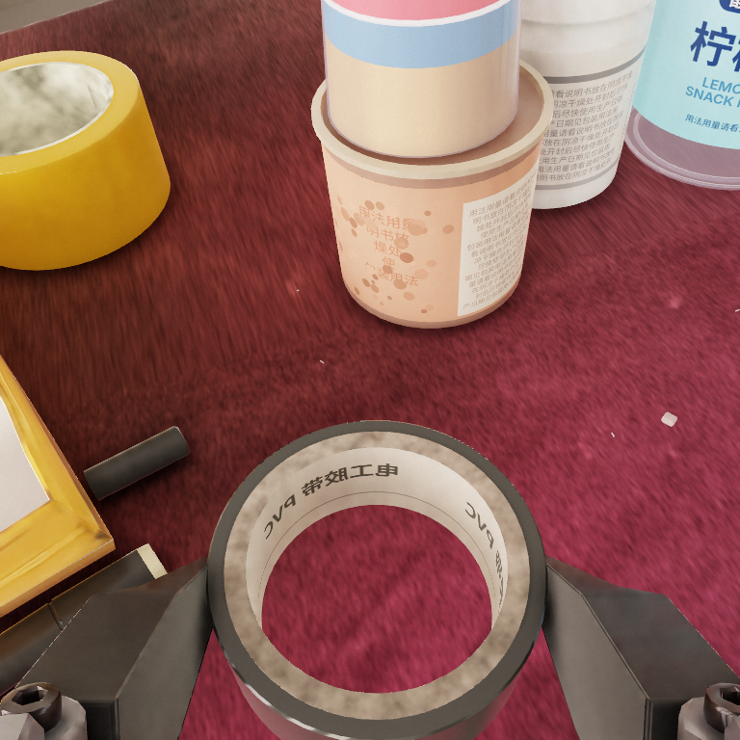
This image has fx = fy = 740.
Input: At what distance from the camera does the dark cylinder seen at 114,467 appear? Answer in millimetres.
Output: 265 millimetres
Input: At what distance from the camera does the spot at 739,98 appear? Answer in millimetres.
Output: 319 millimetres
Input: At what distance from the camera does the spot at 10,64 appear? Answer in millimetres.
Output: 370 millimetres
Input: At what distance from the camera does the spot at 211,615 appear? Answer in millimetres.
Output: 119 millimetres
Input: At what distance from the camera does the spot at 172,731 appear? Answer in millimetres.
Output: 103 millimetres
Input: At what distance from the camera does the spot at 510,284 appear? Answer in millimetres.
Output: 312 millimetres
